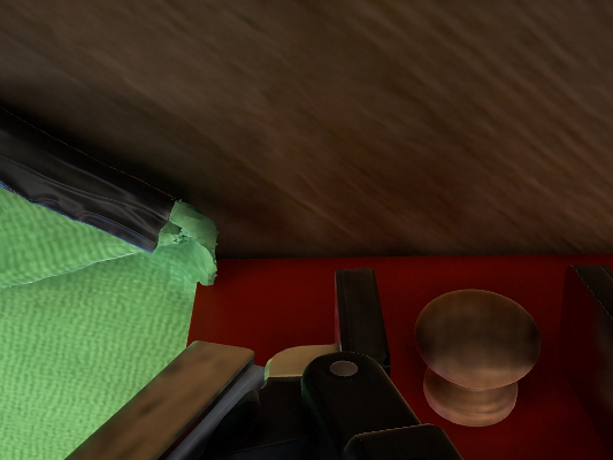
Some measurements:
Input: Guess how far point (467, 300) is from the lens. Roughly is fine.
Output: Point (467, 300) is at a depth of 17 centimeters.
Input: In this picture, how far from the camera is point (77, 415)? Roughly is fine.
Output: From the viewpoint of this photo, point (77, 415) is 25 centimeters away.
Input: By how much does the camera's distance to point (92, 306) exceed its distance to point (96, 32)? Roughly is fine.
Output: The distance from the camera to point (92, 306) minus the distance to point (96, 32) comes out to 5 centimeters.
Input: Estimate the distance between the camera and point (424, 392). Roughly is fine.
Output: The camera depth at point (424, 392) is 18 centimeters.
